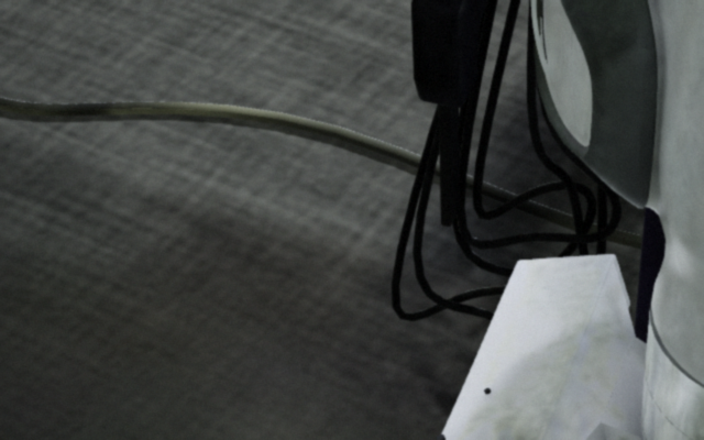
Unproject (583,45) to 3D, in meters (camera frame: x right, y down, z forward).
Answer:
(0.065, -0.049, 0.572)

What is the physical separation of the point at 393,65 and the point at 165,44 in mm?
224

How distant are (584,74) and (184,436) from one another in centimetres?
105.0

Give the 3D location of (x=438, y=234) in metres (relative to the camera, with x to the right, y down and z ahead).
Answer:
(0.075, 0.013, 1.757)

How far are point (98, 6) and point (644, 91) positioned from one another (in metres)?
1.513

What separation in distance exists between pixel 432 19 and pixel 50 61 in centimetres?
119.3

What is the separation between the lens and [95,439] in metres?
1.590

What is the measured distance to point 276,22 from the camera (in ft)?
6.547

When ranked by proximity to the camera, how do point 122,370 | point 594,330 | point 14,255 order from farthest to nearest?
point 14,255 > point 122,370 > point 594,330

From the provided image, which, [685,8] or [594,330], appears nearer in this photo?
[685,8]

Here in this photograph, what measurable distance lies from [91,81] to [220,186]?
203 mm

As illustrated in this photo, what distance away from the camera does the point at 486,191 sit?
5.848ft

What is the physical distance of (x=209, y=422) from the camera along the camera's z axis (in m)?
1.600

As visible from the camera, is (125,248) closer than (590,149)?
No

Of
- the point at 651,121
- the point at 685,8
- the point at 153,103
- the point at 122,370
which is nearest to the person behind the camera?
the point at 685,8

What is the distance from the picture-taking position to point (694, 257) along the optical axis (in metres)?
0.546

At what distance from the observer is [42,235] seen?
1.771 m

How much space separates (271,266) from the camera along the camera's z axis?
1.733m

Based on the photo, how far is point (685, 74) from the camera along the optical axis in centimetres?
52.7

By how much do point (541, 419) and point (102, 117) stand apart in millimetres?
1318

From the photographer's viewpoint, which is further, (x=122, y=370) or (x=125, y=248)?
(x=125, y=248)

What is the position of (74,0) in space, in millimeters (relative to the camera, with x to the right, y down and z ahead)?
(-278, -219, 2033)

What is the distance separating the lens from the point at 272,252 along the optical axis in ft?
5.729
